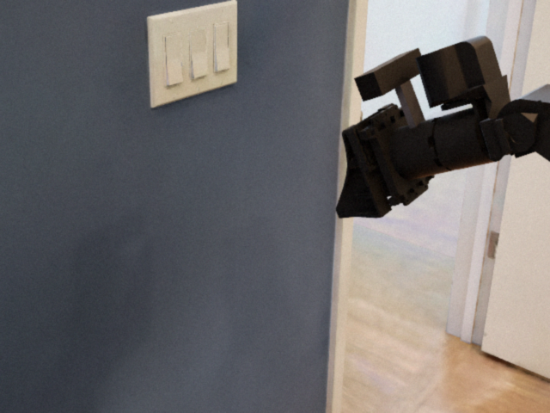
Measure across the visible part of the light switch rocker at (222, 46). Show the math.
True span ≈ 6.1 cm
Edges: (222, 24), (222, 70)
Apparent span = 70 − 24 = 46 px
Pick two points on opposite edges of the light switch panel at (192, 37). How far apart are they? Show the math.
True span ≈ 11.4 cm
Edges: (191, 7), (195, 94)
Apparent span = √((195 − 191)² + (94 − 7)²) = 87 px
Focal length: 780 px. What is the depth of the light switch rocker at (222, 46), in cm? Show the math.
Distance = focal length × true span / apparent span = 780 × 6.1 / 46 = 103.4 cm
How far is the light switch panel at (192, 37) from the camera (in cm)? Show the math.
Distance = focal length × true span / apparent span = 780 × 11.4 / 87 = 102.2 cm
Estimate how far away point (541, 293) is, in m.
2.181
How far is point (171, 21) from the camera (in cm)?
97.3
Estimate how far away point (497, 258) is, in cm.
223.3
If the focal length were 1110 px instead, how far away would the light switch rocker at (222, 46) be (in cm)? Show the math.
Distance = focal length × true span / apparent span = 1110 × 6.1 / 46 = 147.2 cm
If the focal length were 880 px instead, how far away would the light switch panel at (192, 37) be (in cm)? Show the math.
Distance = focal length × true span / apparent span = 880 × 11.4 / 87 = 115.3 cm
